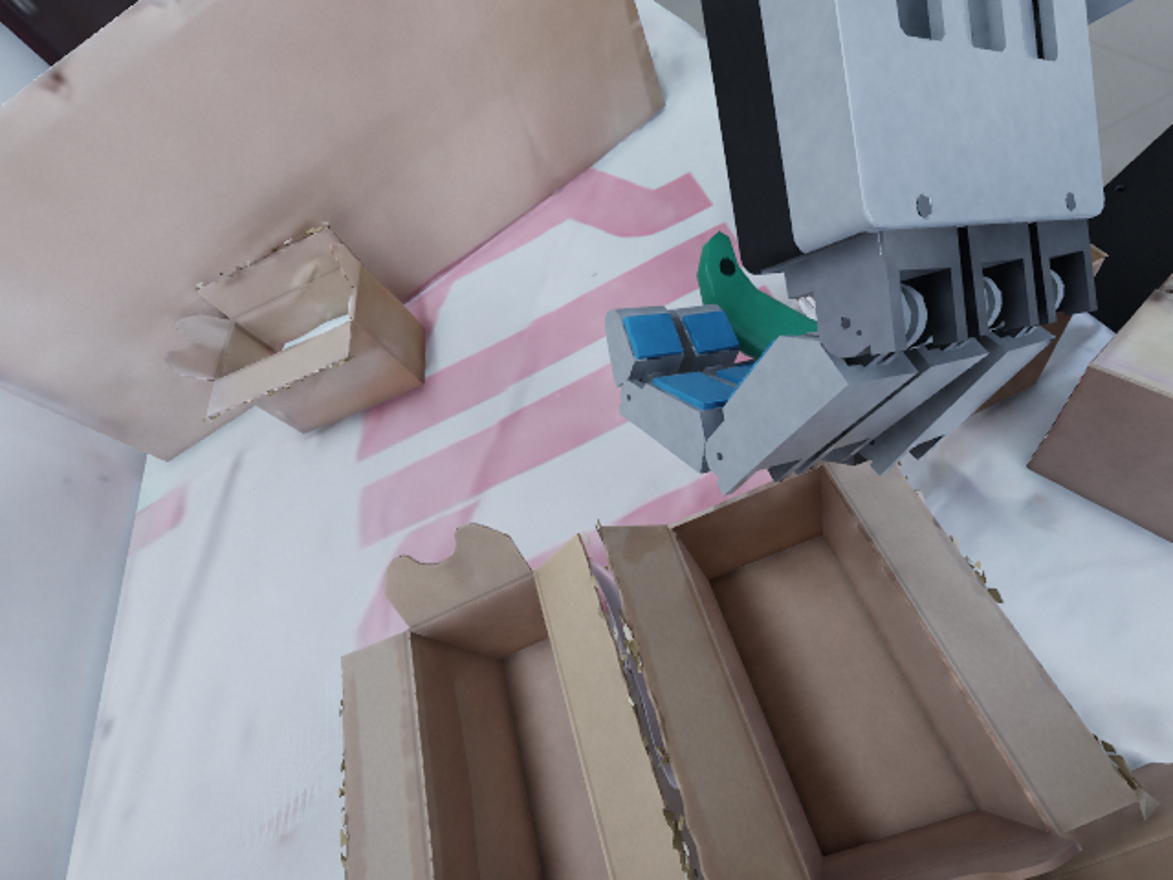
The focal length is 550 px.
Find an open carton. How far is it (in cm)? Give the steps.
Location: (270, 382)
Opposite edges: (214, 383), (392, 293)
Span in pixels = √((392 - 214)² + (383 - 293)²) = 199 px
Physical span ≈ 24.4 cm
Depth = focal length · physical span / span in pixels = 550 · 24.4 / 199 = 67.4 cm
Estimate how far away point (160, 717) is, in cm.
63.9
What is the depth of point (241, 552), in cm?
72.4
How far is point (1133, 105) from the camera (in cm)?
109.7
